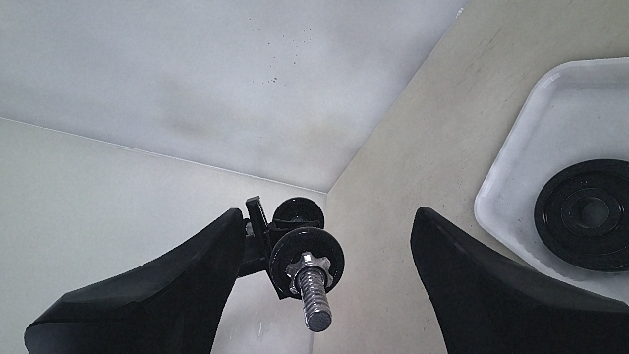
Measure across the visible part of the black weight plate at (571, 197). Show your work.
True size: about 9.1 cm
Edges: (581, 162), (581, 268)
Size in the image = 268 - 162 = 106 px
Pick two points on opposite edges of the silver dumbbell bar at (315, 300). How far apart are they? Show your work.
True size: about 2.3 cm
Edges: (302, 302), (327, 299)
Size in the image = sqrt((327 - 302)^2 + (302 - 299)^2) = 25 px
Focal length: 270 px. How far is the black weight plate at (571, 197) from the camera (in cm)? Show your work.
Distance = focal length * true size / size in the image = 270 * 9.1 / 106 = 23.2 cm
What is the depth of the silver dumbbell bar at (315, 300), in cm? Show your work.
Distance = focal length * true size / size in the image = 270 * 2.3 / 25 = 24.8 cm
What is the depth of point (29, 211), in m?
0.86
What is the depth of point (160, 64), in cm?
69.0
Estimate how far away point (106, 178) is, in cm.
96.7
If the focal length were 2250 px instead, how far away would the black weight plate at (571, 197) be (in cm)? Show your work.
Distance = focal length * true size / size in the image = 2250 * 9.1 / 106 = 193.2 cm
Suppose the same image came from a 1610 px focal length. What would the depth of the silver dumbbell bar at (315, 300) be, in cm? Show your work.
Distance = focal length * true size / size in the image = 1610 * 2.3 / 25 = 148.1 cm
